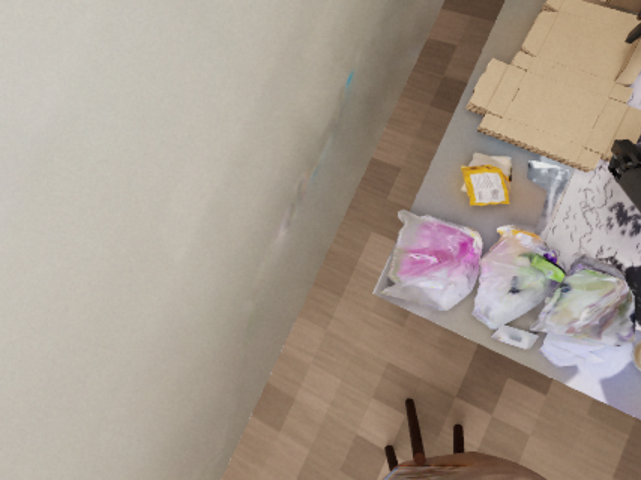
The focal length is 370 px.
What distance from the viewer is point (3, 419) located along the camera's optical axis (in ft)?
1.555

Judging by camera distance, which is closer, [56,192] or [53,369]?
[56,192]

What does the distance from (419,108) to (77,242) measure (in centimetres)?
153.5

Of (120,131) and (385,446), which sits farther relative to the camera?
(385,446)

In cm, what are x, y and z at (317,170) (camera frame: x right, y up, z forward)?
(-0.8, 21.1, 111.7)

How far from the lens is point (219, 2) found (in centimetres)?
51.2

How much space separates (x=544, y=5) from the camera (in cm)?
86.1

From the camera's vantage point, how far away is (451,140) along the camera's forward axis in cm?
88.2

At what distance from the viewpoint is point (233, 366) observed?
115.3 cm

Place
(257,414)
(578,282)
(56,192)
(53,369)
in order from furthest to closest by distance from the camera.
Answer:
1. (257,414)
2. (578,282)
3. (53,369)
4. (56,192)

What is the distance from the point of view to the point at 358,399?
1516 mm

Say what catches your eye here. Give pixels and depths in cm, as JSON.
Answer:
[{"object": "brown flat cardboard blank", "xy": [583, 42], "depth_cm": 82.2}, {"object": "crumpled bag", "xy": [590, 314], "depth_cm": 71.5}, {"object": "yellow package", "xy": [479, 192], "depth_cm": 80.3}]

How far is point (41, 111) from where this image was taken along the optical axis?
14.46 inches

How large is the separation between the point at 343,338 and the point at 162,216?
1.138 meters

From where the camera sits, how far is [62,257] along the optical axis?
454 millimetres

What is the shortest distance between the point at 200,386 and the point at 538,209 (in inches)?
37.06

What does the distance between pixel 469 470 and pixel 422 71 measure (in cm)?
156.5

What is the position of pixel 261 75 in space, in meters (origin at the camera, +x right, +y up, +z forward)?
(-0.105, 0.297, 0.669)
